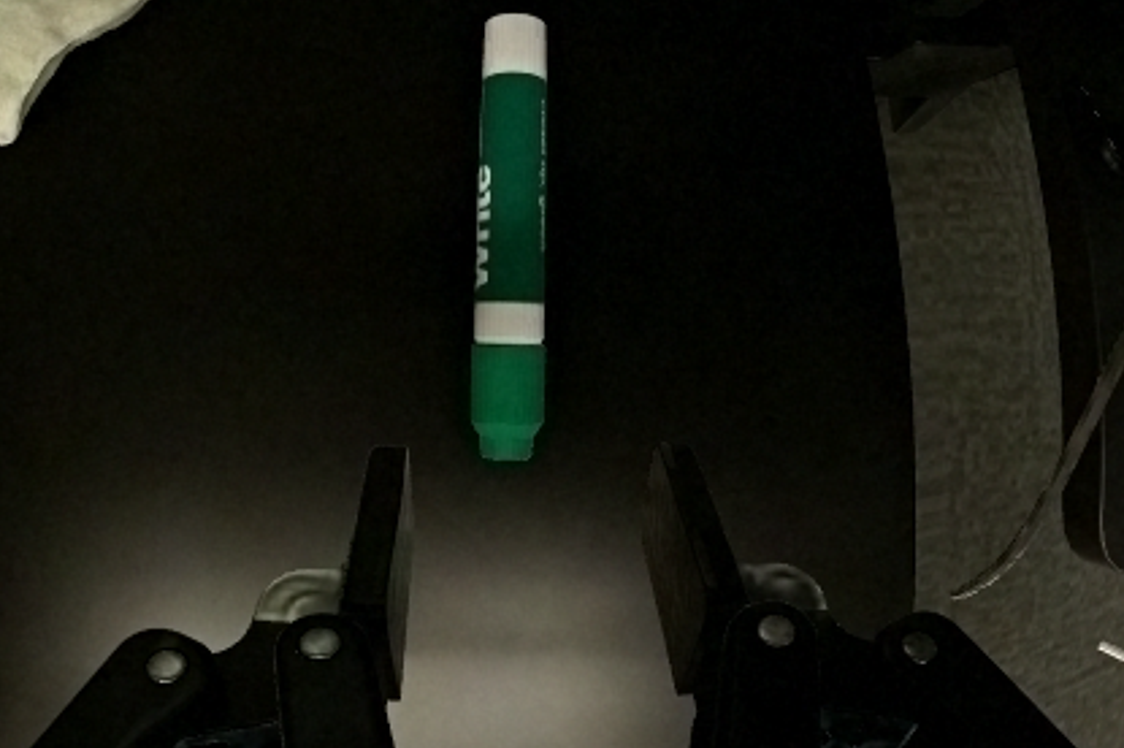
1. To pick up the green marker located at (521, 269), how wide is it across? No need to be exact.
2 cm
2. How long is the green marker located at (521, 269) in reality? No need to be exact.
9 cm
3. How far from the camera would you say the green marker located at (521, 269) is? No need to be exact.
20 cm
